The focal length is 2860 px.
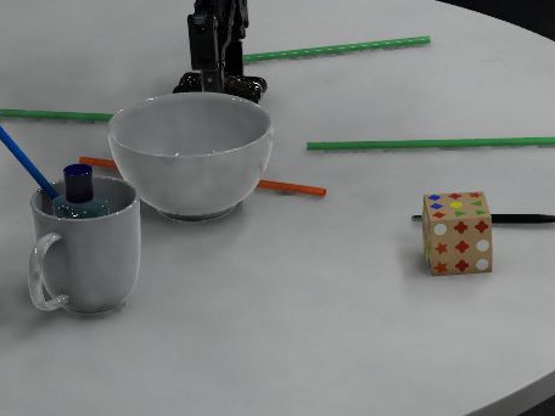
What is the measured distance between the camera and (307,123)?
279.3 centimetres

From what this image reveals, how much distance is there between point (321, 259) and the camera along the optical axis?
2.511 m

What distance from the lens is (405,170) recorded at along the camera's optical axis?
2.679 meters

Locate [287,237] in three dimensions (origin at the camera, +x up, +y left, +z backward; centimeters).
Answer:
(-2.7, -0.9, -255.5)

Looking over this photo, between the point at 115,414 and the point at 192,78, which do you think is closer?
the point at 115,414

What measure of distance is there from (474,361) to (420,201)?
320 mm

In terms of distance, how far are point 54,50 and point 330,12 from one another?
0.303 metres

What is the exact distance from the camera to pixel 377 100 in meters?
2.840

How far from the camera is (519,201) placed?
8.553 feet

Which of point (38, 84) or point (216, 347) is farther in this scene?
point (38, 84)

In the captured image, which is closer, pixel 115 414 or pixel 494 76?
pixel 115 414

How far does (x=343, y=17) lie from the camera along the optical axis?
10.020 ft

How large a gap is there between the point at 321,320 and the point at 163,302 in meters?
0.142

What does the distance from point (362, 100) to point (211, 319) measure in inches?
19.41

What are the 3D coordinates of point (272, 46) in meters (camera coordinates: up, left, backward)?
(0.169, 0.006, -2.984)

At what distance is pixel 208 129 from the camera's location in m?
2.664

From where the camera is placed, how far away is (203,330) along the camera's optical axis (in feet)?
7.859
